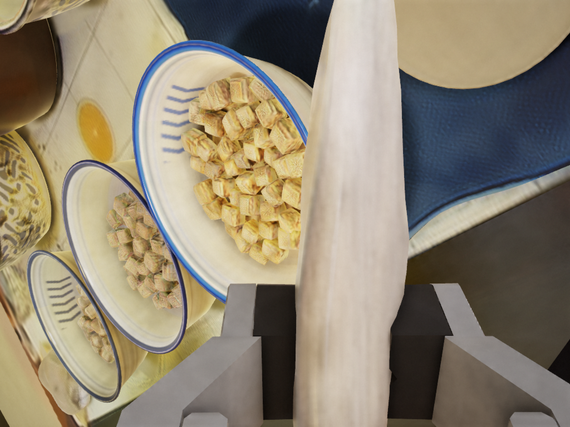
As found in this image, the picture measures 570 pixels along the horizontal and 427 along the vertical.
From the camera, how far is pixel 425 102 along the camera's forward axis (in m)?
0.35

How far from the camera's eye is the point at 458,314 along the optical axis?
0.10m

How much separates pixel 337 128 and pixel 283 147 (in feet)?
0.94

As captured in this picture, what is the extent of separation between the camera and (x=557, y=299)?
119.1 cm

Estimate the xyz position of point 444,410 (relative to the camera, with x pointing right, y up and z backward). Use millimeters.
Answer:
(26, -32, -94)

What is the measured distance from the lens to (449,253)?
4.371ft

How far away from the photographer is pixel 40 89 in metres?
0.64

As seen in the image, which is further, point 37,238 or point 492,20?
point 37,238

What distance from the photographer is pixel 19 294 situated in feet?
3.46

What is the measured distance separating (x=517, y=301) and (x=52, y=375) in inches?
36.78

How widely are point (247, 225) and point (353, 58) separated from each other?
1.127ft

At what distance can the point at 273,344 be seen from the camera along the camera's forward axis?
0.09 metres

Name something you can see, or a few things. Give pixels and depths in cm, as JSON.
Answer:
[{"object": "flat irregular slab", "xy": [346, 328], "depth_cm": 8.0}]

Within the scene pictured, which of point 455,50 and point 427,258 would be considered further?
point 427,258

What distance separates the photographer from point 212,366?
0.08 metres

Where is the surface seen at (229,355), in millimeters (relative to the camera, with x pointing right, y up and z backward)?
(-8, -21, -86)

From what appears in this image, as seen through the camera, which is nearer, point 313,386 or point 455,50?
point 313,386

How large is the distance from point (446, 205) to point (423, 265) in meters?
1.06
